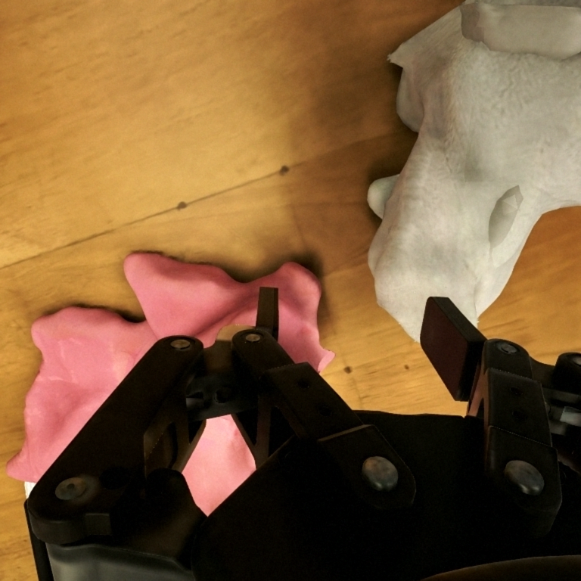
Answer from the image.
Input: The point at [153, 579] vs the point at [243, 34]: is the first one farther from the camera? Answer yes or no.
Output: No
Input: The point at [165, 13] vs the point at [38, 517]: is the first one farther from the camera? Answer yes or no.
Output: Yes
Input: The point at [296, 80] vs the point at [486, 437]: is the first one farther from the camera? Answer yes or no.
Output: Yes
